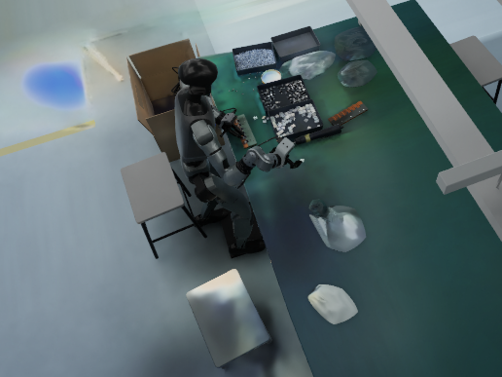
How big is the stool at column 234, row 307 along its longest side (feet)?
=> 1.2
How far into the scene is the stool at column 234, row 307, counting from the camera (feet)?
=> 7.3
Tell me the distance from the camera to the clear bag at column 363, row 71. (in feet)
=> 8.3
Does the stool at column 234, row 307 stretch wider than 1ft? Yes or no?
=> No
